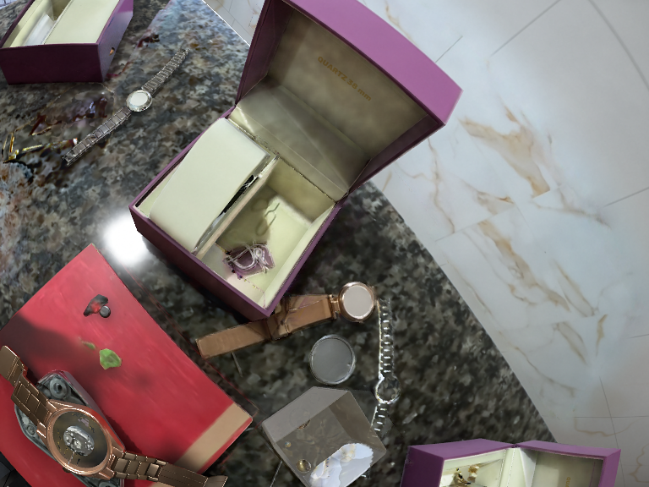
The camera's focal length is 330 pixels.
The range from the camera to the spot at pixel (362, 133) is 224mm.
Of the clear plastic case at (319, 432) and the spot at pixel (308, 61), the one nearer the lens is the spot at pixel (308, 61).
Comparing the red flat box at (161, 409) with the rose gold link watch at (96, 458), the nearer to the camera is the rose gold link watch.
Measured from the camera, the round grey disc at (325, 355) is 247mm away.
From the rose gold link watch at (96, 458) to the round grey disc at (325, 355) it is 181mm.
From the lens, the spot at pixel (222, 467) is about 191mm away.
